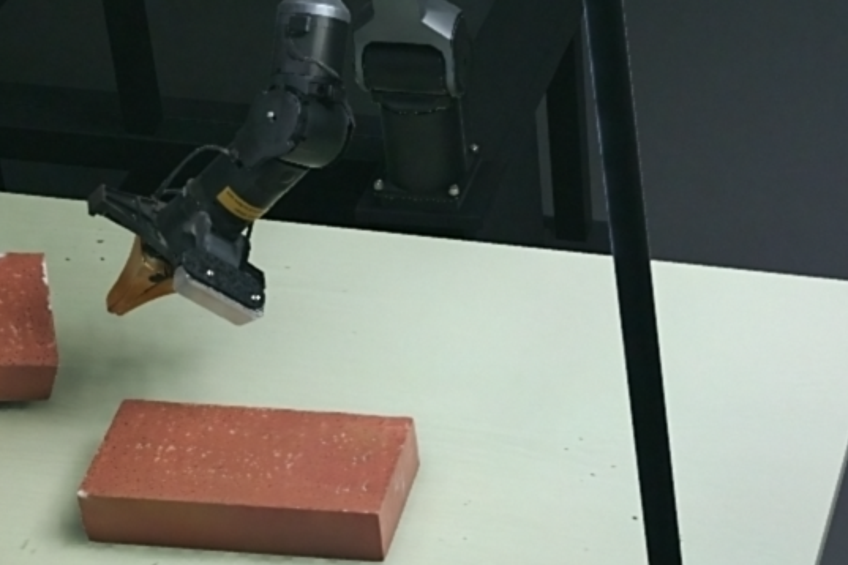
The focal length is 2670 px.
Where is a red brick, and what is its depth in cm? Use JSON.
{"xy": [341, 490], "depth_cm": 203.6}
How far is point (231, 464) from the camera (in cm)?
206.5
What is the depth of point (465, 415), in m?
2.187
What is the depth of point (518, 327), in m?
2.286
